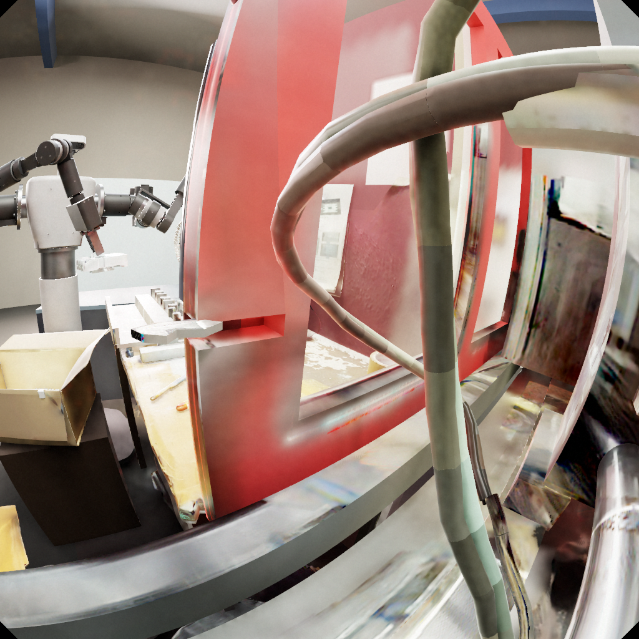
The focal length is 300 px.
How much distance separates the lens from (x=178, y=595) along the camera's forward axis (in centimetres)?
12.3

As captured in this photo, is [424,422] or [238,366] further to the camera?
[424,422]

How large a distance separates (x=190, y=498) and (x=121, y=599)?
6.85 inches

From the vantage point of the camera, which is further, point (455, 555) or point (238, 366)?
point (238, 366)

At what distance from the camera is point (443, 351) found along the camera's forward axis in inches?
3.23

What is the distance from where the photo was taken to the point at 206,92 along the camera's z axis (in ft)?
0.50

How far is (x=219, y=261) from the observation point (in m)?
0.18

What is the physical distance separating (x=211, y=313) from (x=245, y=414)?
8.9cm

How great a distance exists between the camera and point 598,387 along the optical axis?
0.649 ft

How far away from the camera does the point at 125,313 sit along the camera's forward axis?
0.74 meters

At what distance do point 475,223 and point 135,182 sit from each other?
204.5 centimetres

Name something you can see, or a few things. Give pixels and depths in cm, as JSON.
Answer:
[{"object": "plastic cover", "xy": [88, 264], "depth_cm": 58.5}, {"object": "light grey block", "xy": [150, 357], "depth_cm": 55.5}, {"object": "dark box", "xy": [78, 508], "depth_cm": 62.6}]

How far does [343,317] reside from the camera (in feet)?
0.76

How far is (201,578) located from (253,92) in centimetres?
31.7

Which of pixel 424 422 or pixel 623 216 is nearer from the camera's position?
pixel 623 216

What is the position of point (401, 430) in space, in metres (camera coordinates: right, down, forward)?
(0.099, 0.133, 0.339)

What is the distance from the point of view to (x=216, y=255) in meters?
0.17

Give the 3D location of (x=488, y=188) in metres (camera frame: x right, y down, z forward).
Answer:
(0.291, -0.225, 0.433)
